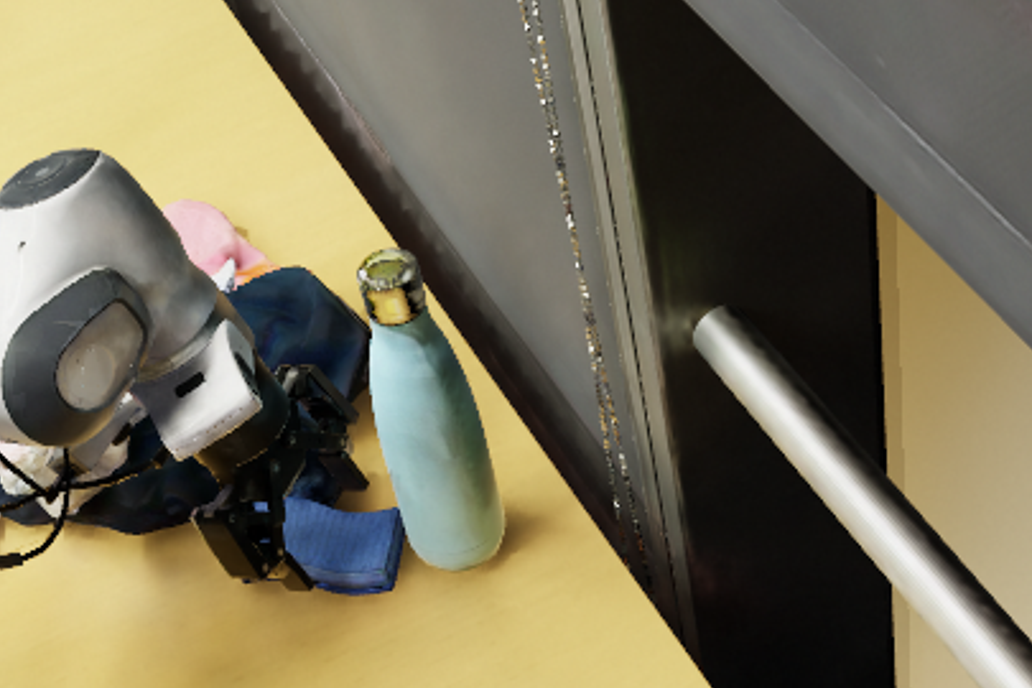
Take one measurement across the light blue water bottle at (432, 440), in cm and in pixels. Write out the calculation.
Physical span ≈ 6.9 cm
Opposite edges: (382, 453), (483, 428)
Apparent span = √((483 - 382)² + (453 - 428)²) = 104 px
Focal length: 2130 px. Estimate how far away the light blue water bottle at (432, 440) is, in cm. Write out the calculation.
Distance from the camera = focal length × physical span / apparent span = 2130 × 6.9 / 104 = 141.3 cm
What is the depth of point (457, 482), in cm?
141.1
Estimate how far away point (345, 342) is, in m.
1.565
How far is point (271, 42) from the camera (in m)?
2.163
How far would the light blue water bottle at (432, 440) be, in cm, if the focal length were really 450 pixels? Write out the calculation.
Distance from the camera = focal length × physical span / apparent span = 450 × 6.9 / 104 = 29.9 cm
